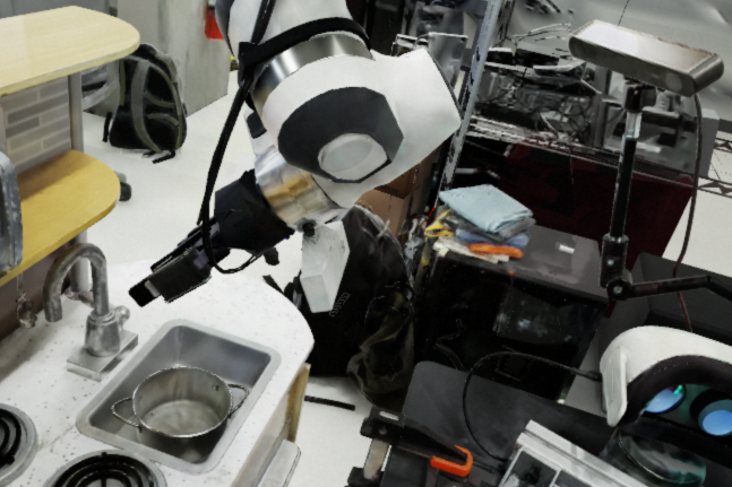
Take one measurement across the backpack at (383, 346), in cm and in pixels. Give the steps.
True size: about 16.1 cm
Endpoints: (350, 346), (413, 347)
Size in pixels = sqrt((413 - 350)^2 + (347 - 346)^2) = 63 px
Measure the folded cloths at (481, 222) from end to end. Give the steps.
True size: about 25.1 cm
Endpoints: (428, 214), (528, 229)
Size in pixels = sqrt((528 - 428)^2 + (229 - 214)^2) = 101 px
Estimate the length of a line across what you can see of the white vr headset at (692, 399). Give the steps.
True size: about 10.8 cm
Endpoints: (676, 447), (714, 341)
Size in pixels = sqrt((714 - 676)^2 + (447 - 341)^2) = 113 px
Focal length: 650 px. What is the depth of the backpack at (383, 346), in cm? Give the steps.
Distance from the camera = focal length * true size / size in pixels = 650 * 16.1 / 63 = 166.1 cm
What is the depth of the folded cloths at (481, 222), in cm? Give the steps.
Distance from the camera = focal length * true size / size in pixels = 650 * 25.1 / 101 = 161.5 cm
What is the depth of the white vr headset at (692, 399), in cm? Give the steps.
Distance from the camera = focal length * true size / size in pixels = 650 * 10.8 / 113 = 62.1 cm
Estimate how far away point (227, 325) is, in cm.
98.7
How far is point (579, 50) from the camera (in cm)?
68.6
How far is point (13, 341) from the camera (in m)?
0.882
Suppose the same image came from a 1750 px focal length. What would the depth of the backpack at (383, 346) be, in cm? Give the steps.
Distance from the camera = focal length * true size / size in pixels = 1750 * 16.1 / 63 = 447.2 cm
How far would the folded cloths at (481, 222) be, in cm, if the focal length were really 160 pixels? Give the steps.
Distance from the camera = focal length * true size / size in pixels = 160 * 25.1 / 101 = 39.8 cm
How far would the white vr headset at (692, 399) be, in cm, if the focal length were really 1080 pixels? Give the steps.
Distance from the camera = focal length * true size / size in pixels = 1080 * 10.8 / 113 = 103.2 cm
